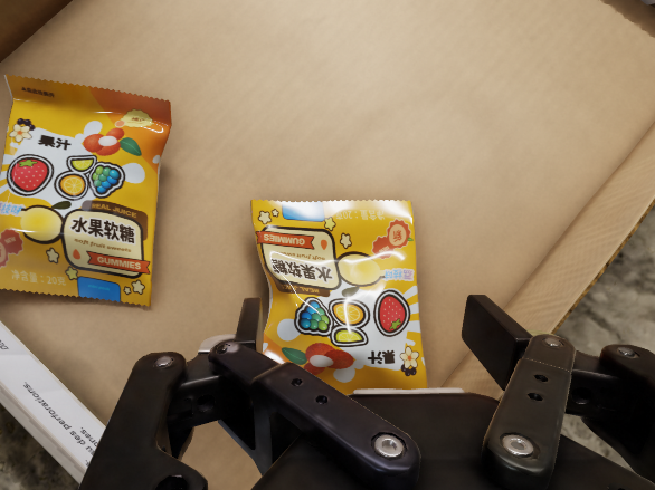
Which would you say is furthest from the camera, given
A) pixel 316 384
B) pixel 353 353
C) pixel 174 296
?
pixel 174 296

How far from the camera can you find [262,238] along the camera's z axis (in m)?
0.19

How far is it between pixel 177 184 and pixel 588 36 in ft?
0.86

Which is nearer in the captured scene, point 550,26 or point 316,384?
point 316,384

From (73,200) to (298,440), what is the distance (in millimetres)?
175

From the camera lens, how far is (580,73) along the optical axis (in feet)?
0.81

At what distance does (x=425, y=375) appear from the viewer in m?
0.19

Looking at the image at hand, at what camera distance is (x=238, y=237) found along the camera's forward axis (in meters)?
0.21

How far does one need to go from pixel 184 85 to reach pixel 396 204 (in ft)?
0.46

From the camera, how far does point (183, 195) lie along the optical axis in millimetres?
209

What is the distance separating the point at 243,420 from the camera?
0.367ft

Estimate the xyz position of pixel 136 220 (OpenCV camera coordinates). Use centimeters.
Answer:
(-9.9, -1.2, 19.1)

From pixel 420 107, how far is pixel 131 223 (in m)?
0.17

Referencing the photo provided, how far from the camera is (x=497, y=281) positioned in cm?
21.2

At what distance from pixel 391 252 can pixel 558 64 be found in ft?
0.52

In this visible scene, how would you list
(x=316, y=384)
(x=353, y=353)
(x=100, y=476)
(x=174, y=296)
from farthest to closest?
1. (x=174, y=296)
2. (x=353, y=353)
3. (x=316, y=384)
4. (x=100, y=476)

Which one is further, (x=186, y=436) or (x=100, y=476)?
(x=186, y=436)

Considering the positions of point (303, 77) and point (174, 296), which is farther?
point (303, 77)

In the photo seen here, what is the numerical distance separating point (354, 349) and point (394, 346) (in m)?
0.02

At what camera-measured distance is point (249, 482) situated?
17.7 centimetres

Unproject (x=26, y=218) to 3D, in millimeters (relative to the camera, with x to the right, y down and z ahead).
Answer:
(-149, -13, 179)

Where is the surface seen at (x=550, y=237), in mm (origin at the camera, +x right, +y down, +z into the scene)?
(122, -3, 220)

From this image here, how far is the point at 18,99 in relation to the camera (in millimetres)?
196
